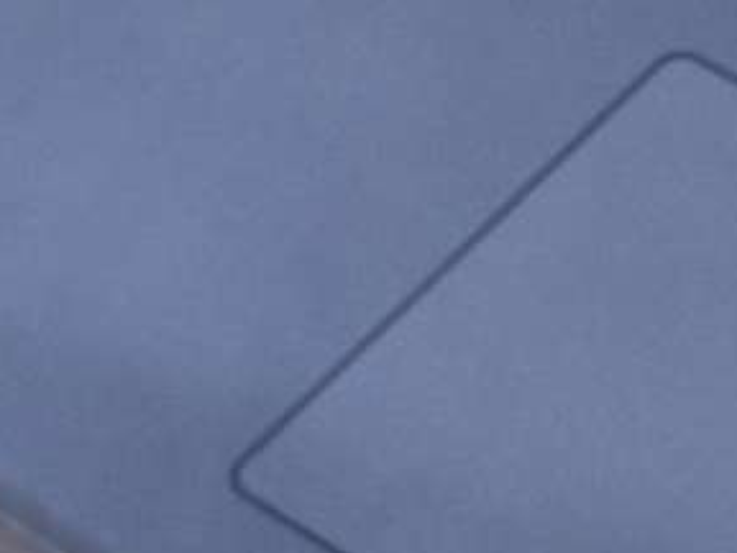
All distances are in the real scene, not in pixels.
Question: Distance from pixel 615,183 to pixel 221,142? A rough figure will do. Don't use digits.
Answer: four centimetres

Question: Estimate the camera's range to pixel 554,500. A rough figure will do. Don't use digits.
Answer: forty-eight centimetres

Question: Tell me the distance from the camera to pixel 520,477. A rough figure will do. Don't use digits.
Answer: forty-eight centimetres

Question: Give the 3D distance separating pixel 651,293 and pixel 520,477. A rough figure will do. Don't use digits.
Answer: three centimetres

Question: What distance is pixel 154,226 from the camera at? A rough figure will do. Don't use digits.
Answer: fifty-one centimetres

Question: distance from camera to pixel 615,183? A rough figure will do. Don't use digits.
Answer: fifty-one centimetres

Question: Find the distance between pixel 221,142 and the camera. A rough figure will do. Don't use digits.
Answer: fifty-two centimetres

